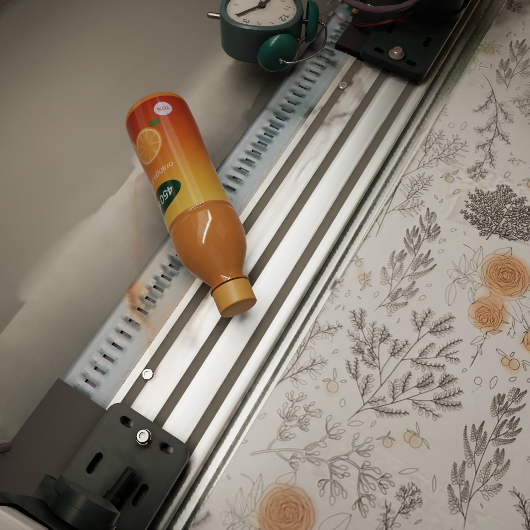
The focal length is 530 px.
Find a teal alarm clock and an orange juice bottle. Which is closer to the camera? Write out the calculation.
Teal alarm clock: pixel (258, 23), depth ≈ 52.1 cm
Orange juice bottle: pixel (152, 123), depth ≈ 44.7 cm
Comparison: 44.7 < 52.1
Closer: orange juice bottle
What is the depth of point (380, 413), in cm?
39.6
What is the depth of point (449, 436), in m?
0.387
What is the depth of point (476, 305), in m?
0.430
